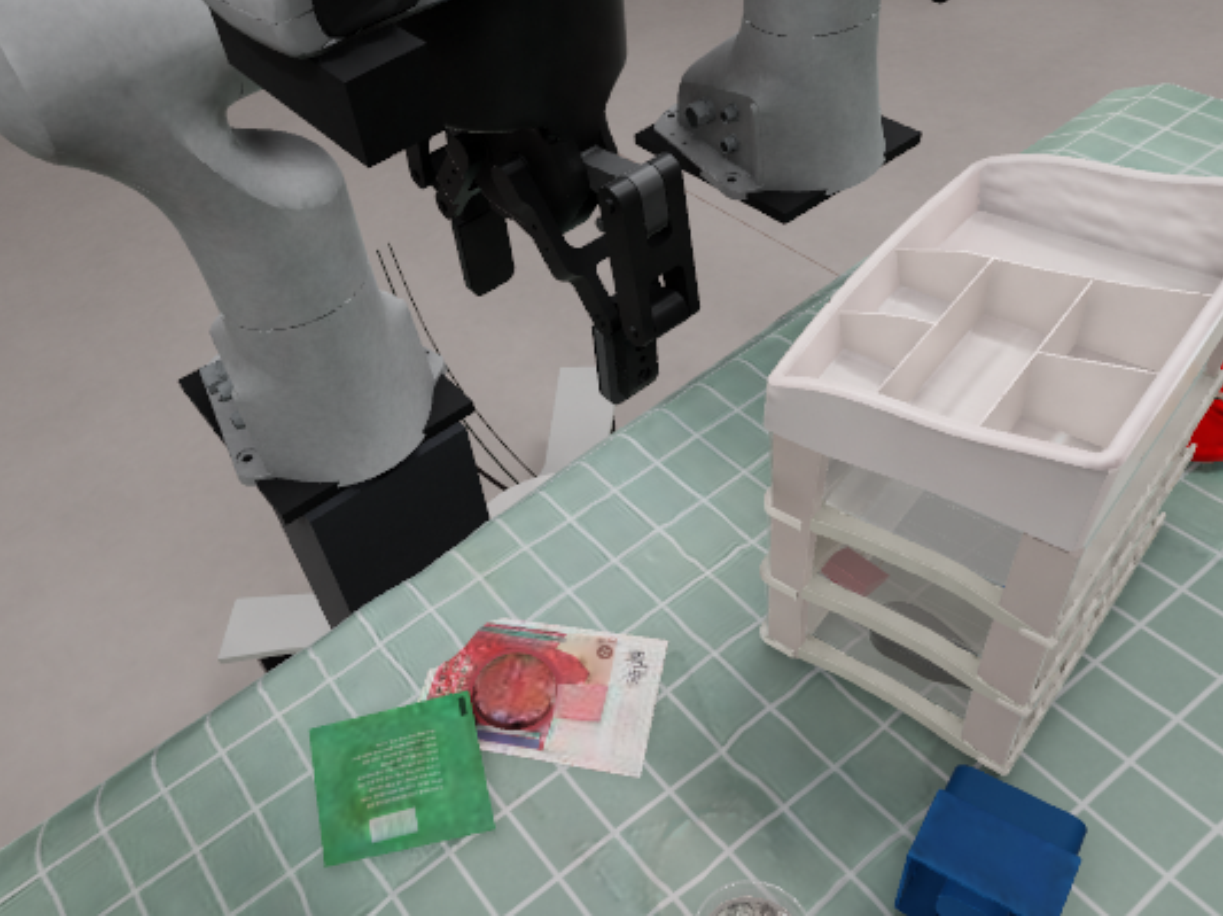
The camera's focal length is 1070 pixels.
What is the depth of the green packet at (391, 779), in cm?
62.7
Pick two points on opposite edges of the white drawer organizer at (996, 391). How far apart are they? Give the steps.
Real size ≈ 30.5 cm
Opposite edges: (840, 676), (1122, 167)
Size in the image = sqrt((1122 - 840)^2 + (676 - 167)^2) = 582 px
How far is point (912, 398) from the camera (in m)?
0.514
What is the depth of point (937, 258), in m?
0.543
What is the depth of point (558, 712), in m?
0.643
